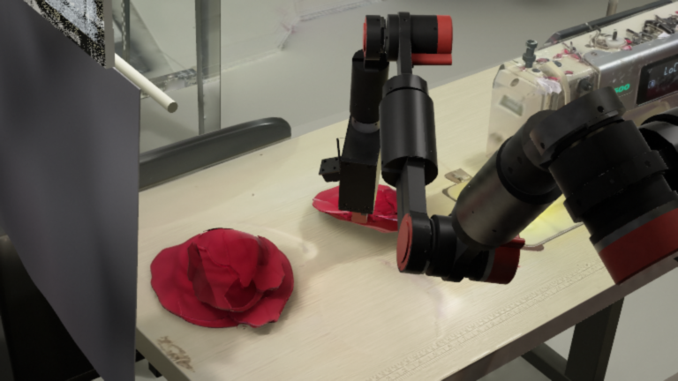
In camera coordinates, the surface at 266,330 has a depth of 1.5 m.
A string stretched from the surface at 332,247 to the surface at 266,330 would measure 0.2 m.
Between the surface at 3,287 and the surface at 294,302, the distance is 0.5 m.
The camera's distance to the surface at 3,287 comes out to 1.7 m.
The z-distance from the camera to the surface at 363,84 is 1.4 m.
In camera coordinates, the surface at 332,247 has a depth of 1.7 m.
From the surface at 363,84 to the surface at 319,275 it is 0.3 m.
